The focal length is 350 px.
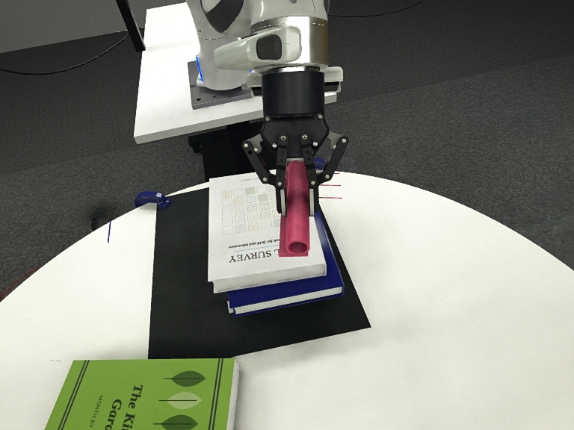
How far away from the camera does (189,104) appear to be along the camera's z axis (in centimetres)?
107.6

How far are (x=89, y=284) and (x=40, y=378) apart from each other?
17.5 centimetres

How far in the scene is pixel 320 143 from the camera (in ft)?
1.405

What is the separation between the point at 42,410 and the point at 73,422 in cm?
10.1

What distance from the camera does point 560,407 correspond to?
19.18 inches

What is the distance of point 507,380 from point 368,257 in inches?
11.05

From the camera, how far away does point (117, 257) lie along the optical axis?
2.402 ft

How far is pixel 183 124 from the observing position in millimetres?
1007

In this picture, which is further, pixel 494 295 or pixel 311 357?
pixel 494 295

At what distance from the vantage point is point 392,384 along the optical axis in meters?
0.526

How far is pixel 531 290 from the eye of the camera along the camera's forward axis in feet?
1.980

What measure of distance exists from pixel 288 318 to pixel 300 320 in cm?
2.0

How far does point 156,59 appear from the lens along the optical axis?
1319mm

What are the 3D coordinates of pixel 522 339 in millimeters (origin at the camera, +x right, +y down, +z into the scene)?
(368, 195, 552)

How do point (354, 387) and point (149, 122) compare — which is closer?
point (354, 387)

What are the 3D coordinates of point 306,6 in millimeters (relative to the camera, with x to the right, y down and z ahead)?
(20, -215, 362)

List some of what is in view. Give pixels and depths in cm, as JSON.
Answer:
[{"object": "blue curved handle", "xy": [140, 200], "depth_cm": 82.5}, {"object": "blue book", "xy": [294, 295], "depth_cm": 54.8}]
